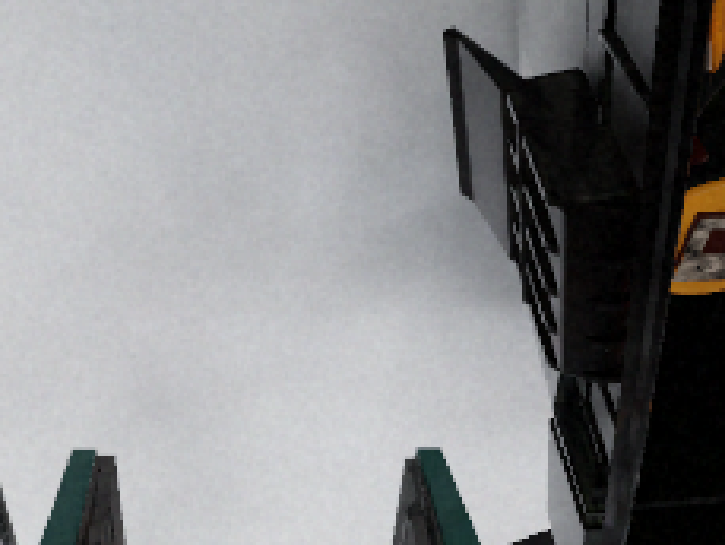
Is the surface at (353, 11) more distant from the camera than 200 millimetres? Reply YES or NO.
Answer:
YES
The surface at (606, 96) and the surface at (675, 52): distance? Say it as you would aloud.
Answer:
forty-five millimetres
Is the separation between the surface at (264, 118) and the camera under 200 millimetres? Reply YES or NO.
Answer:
NO
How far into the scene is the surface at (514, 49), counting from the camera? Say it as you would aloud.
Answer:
two hundred eighty-seven millimetres
